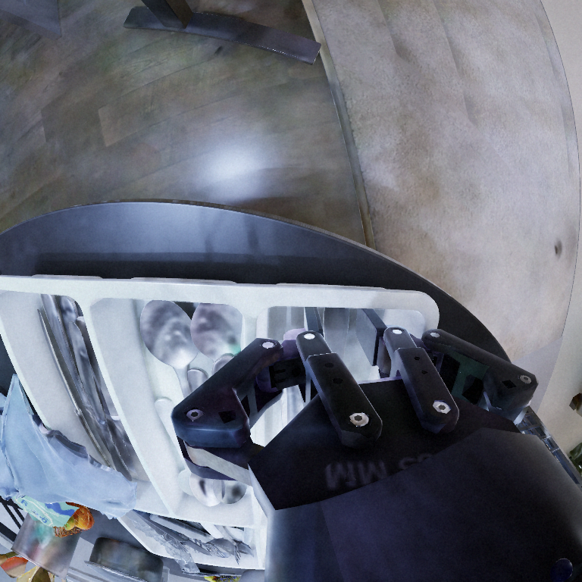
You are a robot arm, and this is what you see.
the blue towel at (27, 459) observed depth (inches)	7
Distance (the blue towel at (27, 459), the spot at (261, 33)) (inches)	42
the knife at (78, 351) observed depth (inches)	7
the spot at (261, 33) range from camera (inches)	25
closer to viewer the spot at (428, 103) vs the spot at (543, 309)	spot at (428, 103)
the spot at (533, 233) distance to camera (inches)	36
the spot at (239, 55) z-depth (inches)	26
